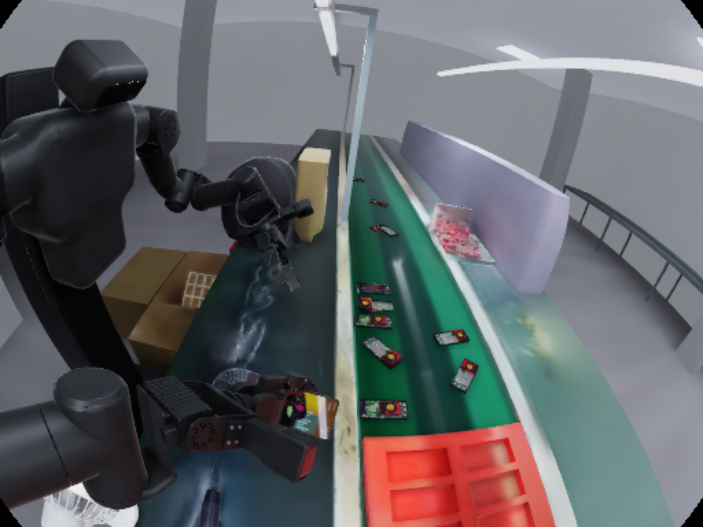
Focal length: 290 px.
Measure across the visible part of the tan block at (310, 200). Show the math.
Real span ≈ 37.7 cm
Opposite edges: (307, 241), (315, 148)
Apparent span = √((315 − 307)² + (241 − 148)²) = 93 px
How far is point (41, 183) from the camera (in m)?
0.222
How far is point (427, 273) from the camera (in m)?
1.104
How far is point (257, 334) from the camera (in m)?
0.720
